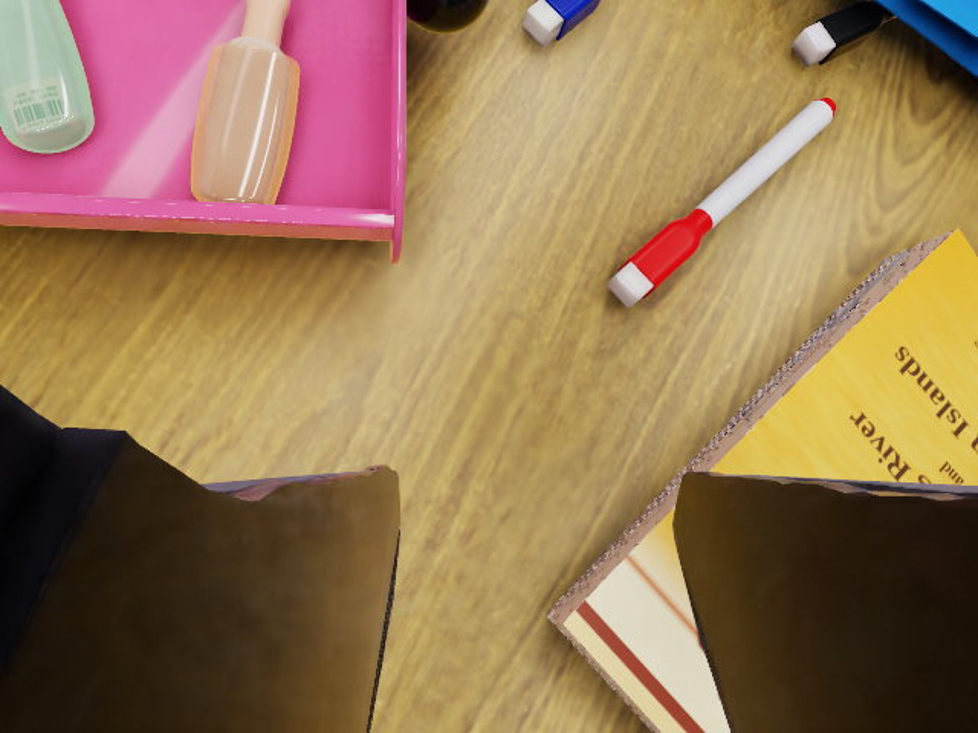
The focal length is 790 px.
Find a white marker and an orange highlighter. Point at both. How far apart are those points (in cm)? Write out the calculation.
White marker: at (725, 197), depth ≈ 26.4 cm
Orange highlighter: at (249, 119), depth ≈ 22.3 cm
Difference across the image ≈ 14.8 cm
Depth difference = 26.4 − 22.3 = 4.1 cm
Straight-line distance = √(difference across the image² + depth difference²) = √(14.8² + 4.1²) = 15.4 cm
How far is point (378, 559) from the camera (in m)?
0.094
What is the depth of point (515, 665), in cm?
23.2
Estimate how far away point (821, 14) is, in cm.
30.1
